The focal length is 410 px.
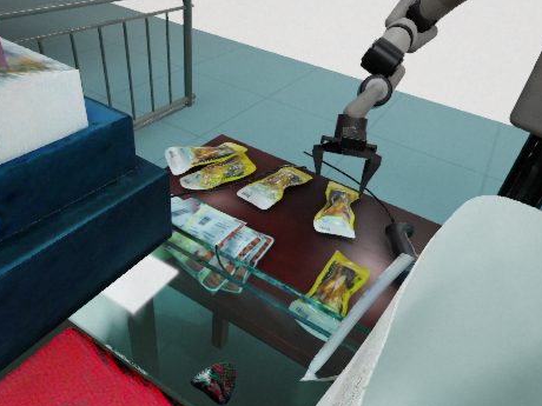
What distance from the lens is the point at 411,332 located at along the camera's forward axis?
34.9 centimetres

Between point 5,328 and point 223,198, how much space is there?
18.58 inches

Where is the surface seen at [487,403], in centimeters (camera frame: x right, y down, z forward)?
(18.3, 16.9, 35.4)

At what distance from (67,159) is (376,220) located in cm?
58.7

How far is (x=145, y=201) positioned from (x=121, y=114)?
10.5 cm

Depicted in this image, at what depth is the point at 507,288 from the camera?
1.022 feet

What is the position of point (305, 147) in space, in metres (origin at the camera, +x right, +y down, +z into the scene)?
(0.218, -0.348, 2.547)

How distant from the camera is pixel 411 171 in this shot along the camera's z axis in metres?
2.467

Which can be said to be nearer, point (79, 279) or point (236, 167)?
point (79, 279)

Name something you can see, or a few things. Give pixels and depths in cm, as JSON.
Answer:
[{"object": "glass display counter", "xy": [149, 306], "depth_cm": 47.8}, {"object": "yellow snack packet", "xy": [339, 195], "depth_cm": 83.4}]

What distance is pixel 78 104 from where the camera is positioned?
1.266 feet

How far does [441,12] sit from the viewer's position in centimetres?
86.9

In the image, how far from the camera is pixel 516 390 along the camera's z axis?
13.07 inches

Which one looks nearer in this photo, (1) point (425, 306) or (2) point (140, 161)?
(1) point (425, 306)

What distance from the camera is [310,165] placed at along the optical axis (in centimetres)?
239.2

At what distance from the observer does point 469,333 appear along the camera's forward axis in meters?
0.339

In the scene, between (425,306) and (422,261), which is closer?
(422,261)

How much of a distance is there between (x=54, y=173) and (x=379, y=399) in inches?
14.53
